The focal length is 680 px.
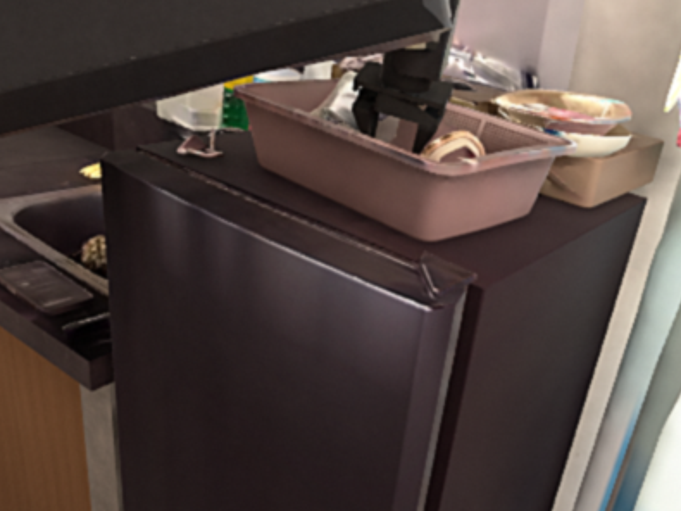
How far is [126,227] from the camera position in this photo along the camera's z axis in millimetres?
844

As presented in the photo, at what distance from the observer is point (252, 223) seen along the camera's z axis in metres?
0.708

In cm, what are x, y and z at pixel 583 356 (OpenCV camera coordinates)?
(35.9, 14.9, 95.8)

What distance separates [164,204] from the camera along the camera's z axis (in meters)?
0.771

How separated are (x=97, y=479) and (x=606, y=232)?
87.6cm

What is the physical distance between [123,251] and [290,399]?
30.4cm

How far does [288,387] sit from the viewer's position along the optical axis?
2.315ft

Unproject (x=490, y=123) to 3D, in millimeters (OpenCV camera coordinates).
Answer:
(190, -164, 843)

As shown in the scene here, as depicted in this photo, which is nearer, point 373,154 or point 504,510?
point 373,154

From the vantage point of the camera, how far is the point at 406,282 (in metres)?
0.614

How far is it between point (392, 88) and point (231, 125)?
835mm

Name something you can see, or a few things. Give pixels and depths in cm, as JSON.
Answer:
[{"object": "black smartphone", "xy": [47, 280], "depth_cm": 114.9}, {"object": "fridge", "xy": [259, 377], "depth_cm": 73.3}]

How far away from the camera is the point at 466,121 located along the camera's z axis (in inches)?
34.23

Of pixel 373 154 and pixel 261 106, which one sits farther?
pixel 261 106

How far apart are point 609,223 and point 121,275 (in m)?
0.617

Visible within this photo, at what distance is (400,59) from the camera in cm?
70.3

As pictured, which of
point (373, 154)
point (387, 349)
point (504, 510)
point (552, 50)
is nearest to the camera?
point (387, 349)

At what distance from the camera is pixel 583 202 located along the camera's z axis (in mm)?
851
